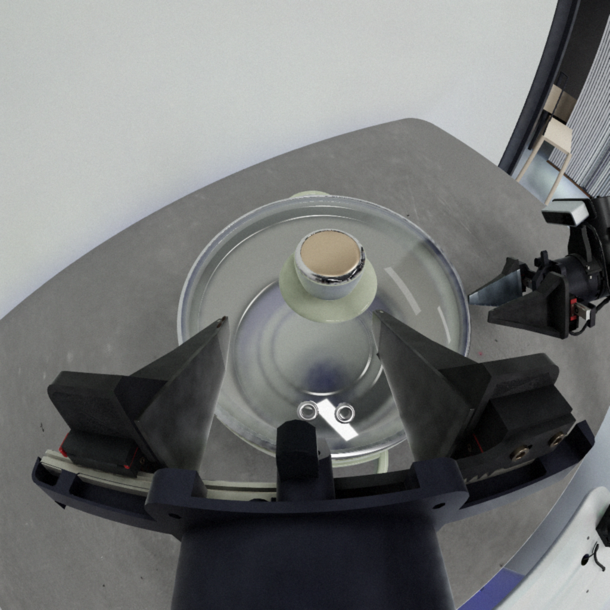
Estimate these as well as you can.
### Out of the surface at [186, 109] and the surface at [596, 251], which is closer to the end effector?
The surface at [596, 251].

### Tell me the along-axis distance from the gripper's tips to the surface at [349, 267]. Use millimeters.
Roughly 47mm.

### to point at the surface at [349, 267] how must the gripper move in left right and up down
Use millimeters.
30mm right, then 11mm up.

